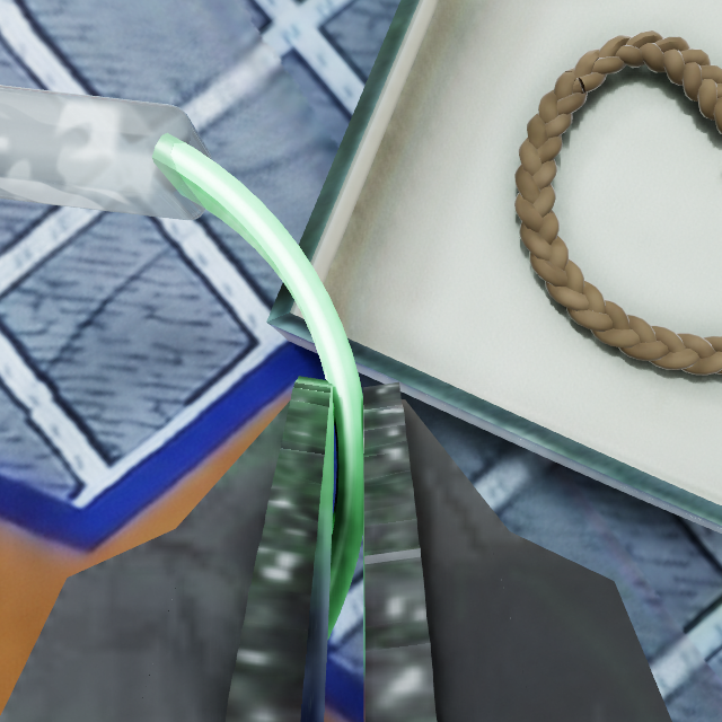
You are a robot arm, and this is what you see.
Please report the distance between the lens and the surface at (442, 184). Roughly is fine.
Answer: 5 inches
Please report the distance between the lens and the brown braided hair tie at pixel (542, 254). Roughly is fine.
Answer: 5 inches
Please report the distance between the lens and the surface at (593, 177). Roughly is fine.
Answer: 5 inches
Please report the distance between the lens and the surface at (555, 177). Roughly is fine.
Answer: 5 inches
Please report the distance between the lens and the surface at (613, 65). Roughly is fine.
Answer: 5 inches
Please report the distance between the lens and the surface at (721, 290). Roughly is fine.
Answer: 5 inches
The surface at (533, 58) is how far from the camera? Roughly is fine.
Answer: 5 inches
